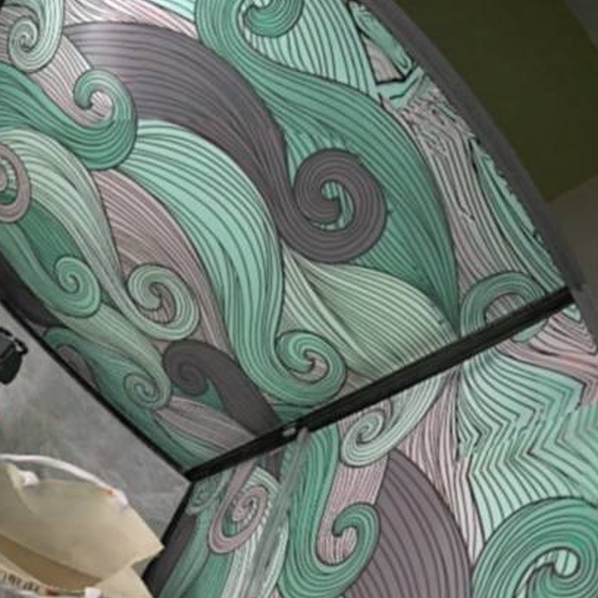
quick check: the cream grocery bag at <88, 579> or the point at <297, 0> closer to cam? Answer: point at <297, 0>
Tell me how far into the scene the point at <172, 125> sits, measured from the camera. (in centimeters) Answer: 63.3
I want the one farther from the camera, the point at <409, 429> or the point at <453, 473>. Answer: point at <409, 429>
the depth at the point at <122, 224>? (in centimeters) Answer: 74.9
